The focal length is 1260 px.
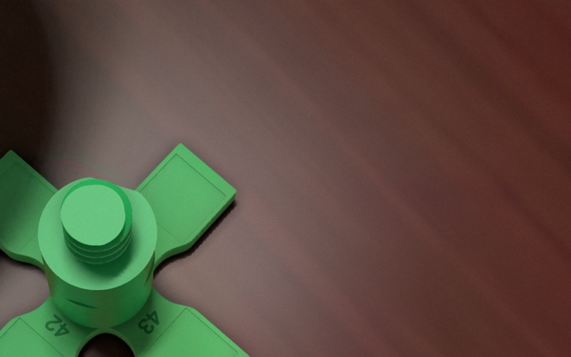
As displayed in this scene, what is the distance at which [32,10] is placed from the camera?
55.9 centimetres

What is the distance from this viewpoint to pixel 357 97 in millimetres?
566

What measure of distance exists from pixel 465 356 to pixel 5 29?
9.62 inches

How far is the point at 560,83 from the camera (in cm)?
58.0

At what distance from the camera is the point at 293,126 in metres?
0.558

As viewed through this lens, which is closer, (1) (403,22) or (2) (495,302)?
(2) (495,302)

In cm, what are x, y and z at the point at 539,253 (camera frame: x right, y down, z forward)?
(11.1, 3.3, 55.3)

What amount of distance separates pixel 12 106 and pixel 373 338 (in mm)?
184

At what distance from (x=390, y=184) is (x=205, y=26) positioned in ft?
0.357

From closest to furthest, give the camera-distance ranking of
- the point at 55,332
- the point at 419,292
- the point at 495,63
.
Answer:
1. the point at 55,332
2. the point at 419,292
3. the point at 495,63

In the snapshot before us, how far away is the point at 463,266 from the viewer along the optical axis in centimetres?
54.7

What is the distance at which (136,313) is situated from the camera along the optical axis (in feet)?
1.671

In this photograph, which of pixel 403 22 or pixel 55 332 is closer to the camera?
pixel 55 332

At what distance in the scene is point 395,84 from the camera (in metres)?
0.570

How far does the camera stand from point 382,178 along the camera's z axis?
0.555 metres

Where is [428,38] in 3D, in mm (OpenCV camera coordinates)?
(66, -64, 579)

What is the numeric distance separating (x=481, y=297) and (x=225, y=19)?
16.7 centimetres
